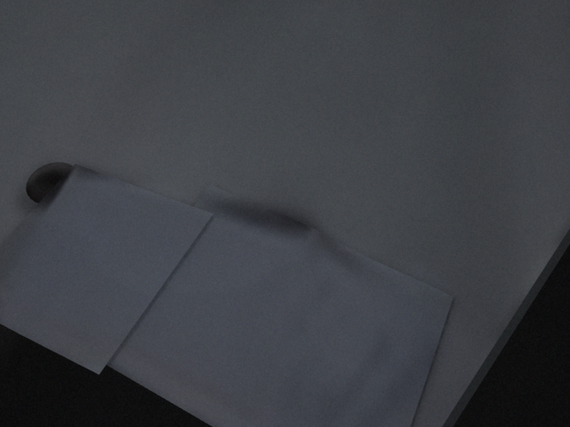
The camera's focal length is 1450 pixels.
[INFO] the surface at (445, 184) camera distance (m): 1.5
[INFO] the white paper sheets at (61, 283) observed depth (m): 1.5
[INFO] Distance (the white paper sheets at (61, 283), the surface at (150, 139)) (m): 0.2
[INFO] distance between the surface at (486, 196) and the surface at (227, 241) (m): 0.3
[INFO] range to the surface at (227, 241) (m): 1.5
